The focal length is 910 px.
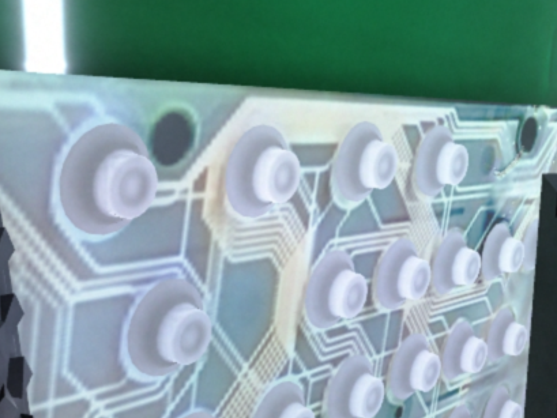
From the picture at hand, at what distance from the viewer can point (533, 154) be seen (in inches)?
7.42

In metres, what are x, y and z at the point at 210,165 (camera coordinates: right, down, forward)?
(-0.008, -0.005, 0.112)

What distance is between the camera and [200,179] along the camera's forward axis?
0.111m

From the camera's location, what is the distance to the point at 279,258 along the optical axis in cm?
12.8

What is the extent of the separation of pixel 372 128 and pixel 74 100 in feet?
0.187

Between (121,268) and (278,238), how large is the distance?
0.094 ft

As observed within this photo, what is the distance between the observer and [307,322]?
0.448 ft

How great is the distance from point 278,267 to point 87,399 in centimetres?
3.5

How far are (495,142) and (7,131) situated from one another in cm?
10.9

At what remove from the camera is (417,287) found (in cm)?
15.2

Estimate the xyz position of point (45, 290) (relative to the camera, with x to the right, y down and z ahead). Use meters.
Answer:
(-0.025, 0.009, 0.096)

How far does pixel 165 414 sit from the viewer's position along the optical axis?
0.380 ft

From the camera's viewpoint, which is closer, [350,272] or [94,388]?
[94,388]

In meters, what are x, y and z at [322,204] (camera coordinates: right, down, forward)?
(0.006, -0.001, 0.133)

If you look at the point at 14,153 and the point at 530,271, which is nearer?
the point at 14,153

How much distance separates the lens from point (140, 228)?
10.5 cm

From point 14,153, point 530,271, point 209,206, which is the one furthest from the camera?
point 530,271

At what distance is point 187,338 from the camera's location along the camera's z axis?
0.109 meters

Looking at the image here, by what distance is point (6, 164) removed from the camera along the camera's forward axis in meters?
0.089

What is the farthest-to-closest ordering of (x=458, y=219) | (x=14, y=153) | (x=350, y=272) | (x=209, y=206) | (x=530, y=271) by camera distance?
(x=530, y=271)
(x=458, y=219)
(x=350, y=272)
(x=209, y=206)
(x=14, y=153)

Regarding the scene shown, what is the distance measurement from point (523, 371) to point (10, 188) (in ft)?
0.495

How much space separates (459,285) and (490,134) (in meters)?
0.030

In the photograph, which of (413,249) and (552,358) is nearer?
(552,358)
